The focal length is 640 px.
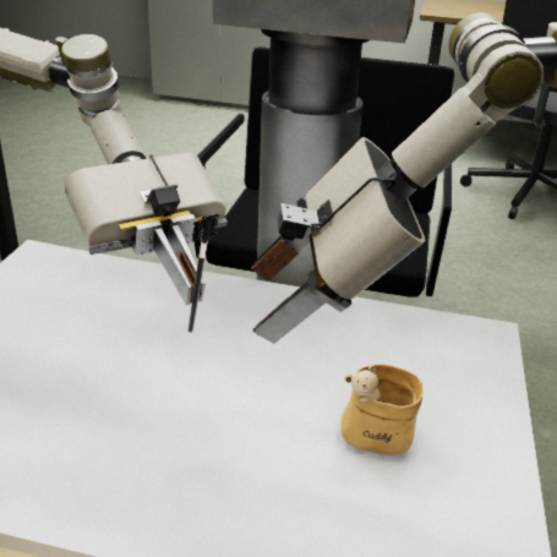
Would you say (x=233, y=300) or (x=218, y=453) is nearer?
(x=218, y=453)

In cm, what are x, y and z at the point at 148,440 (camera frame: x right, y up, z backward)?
(-14.4, -17.9, -73.1)

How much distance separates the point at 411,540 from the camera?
2.082 ft

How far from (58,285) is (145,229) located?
1.299ft

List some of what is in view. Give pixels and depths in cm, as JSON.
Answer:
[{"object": "brown sack shaped holder", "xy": [391, 432], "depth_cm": 69.6}]

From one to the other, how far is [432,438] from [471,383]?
0.395 feet

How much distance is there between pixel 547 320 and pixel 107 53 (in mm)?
1861

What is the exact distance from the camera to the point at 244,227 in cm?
172.1

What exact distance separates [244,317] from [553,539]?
0.99 m

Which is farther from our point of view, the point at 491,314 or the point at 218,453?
the point at 491,314

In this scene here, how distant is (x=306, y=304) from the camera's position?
0.58m

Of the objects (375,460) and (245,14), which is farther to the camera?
(245,14)

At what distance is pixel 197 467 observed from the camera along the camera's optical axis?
27.61 inches

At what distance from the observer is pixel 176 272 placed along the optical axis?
0.63 meters

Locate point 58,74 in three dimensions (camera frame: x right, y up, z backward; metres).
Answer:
(-0.259, 0.241, -0.749)

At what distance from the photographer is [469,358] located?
87.5 cm

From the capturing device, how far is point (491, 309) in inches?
86.70

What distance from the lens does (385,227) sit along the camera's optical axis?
0.51 metres
